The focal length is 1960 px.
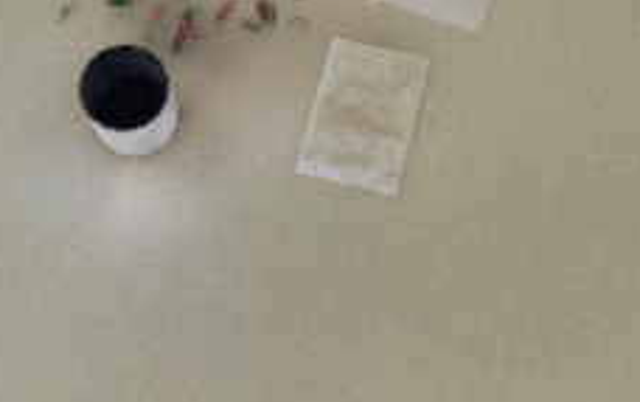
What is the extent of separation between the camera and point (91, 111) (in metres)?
1.912

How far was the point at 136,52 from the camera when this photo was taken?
186.9 cm

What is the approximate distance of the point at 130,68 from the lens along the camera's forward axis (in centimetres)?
192.6

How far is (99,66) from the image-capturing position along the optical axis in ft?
6.172

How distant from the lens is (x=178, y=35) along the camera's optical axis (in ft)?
6.436

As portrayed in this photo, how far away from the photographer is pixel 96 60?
1863 mm

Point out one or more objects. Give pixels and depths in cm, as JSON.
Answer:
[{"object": "white bin cup", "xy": [122, 94], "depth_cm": 194.7}, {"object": "clear plastic zip bag", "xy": [363, 150], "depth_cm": 193.2}]

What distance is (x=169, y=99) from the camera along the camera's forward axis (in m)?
1.874

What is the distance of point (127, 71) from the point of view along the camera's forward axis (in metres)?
1.933

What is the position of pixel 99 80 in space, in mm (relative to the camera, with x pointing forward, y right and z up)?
(1911, -215, 118)

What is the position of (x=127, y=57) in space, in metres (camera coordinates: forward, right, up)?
(1.890, -0.185, 0.138)
